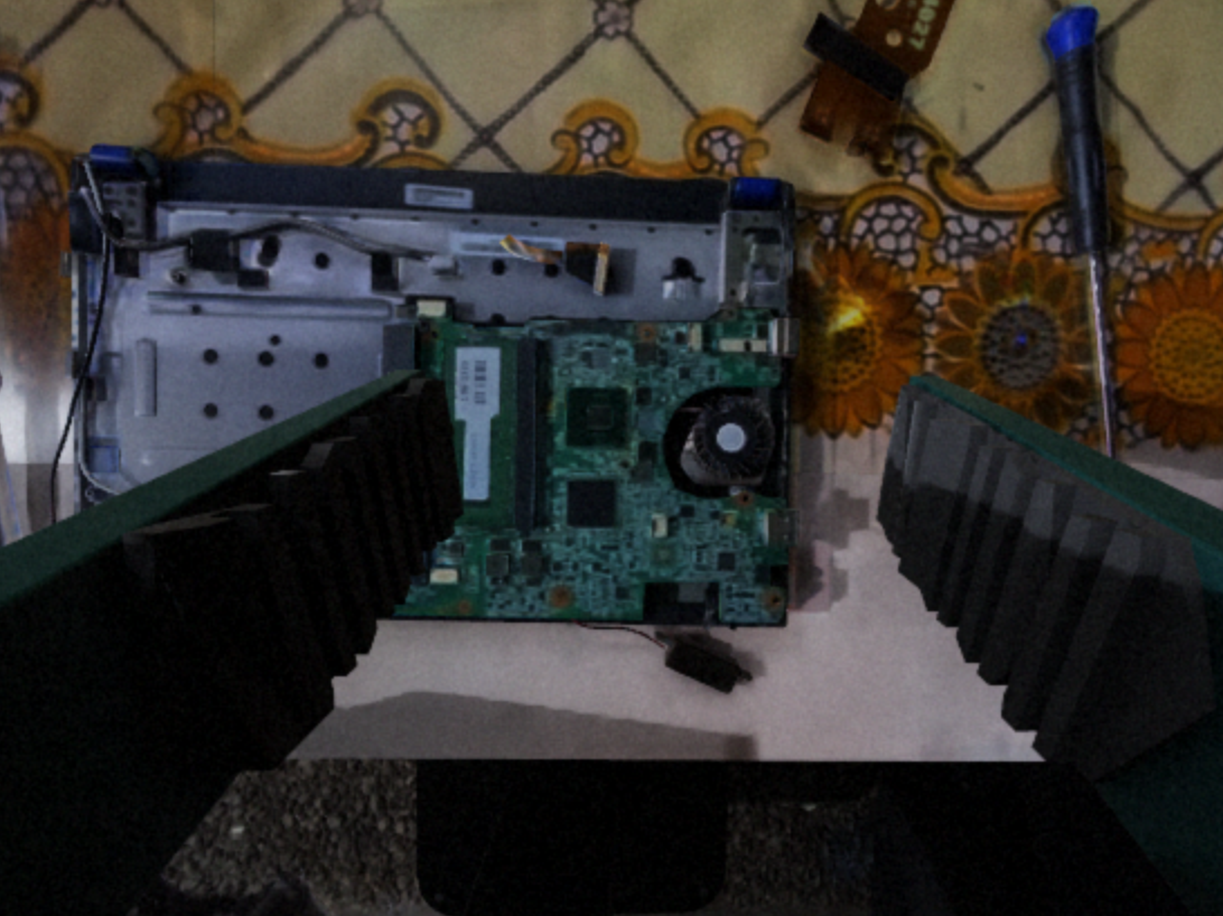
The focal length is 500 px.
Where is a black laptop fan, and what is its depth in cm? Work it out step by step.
Position in the image: (722, 455)
Edge pixels: (724, 394), (724, 485)
Span in pixels = 485 - 394 = 91 px
Physical span ~ 3.6 cm
Distance from the camera = focal length * physical span / span in pixels = 500 * 3.6 / 91 = 19.8 cm
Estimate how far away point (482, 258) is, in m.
0.19
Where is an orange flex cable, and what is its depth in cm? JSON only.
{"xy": [861, 59], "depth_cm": 20.3}
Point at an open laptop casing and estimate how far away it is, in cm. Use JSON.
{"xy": [231, 263], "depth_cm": 18.7}
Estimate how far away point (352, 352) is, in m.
0.19
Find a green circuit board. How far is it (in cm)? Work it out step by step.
Position in the image: (545, 408)
Edge pixels: (586, 620), (593, 320)
Span in pixels = sqrt((593 - 586)**2 + (620 - 320)**2) = 300 px
Physical span ~ 11.4 cm
Distance from the camera = focal length * physical span / span in pixels = 500 * 11.4 / 300 = 19.0 cm
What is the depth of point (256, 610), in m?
0.04
